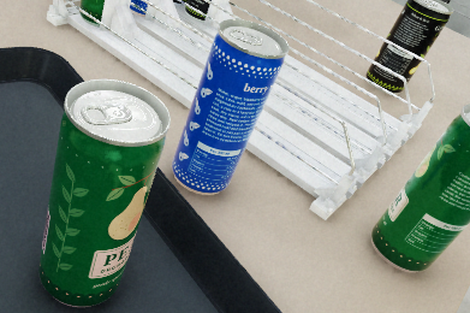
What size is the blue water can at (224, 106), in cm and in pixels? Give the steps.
True span ≈ 13.9 cm
Edge pixels: (190, 191), (259, 24)
Span in the image = √((259 − 190)² + (191 − 24)²) = 181 px
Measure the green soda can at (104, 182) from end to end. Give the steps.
True span ≈ 13.3 cm
Edge pixels: (82, 306), (123, 82)
Span in the image = √((123 − 82)² + (306 − 82)²) = 228 px
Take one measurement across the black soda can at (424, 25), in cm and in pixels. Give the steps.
True span ≈ 5.3 cm
Edge pixels: (400, 12), (439, 34)
Span in the image = √((439 − 400)² + (34 − 12)²) = 45 px
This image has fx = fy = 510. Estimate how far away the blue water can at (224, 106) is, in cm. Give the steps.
Distance from the camera = focal length × true span ÷ span in the image = 510 × 13.9 ÷ 181 = 39.2 cm
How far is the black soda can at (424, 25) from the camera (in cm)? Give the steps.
Distance from the camera = focal length × true span ÷ span in the image = 510 × 5.3 ÷ 45 = 60.1 cm
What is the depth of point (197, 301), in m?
0.336
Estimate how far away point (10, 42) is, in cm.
53.1
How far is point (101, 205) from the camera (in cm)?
25.1
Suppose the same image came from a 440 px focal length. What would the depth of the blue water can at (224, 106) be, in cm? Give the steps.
Distance from the camera = focal length × true span ÷ span in the image = 440 × 13.9 ÷ 181 = 33.8 cm
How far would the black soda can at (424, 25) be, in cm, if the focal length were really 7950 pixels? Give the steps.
Distance from the camera = focal length × true span ÷ span in the image = 7950 × 5.3 ÷ 45 = 936.3 cm
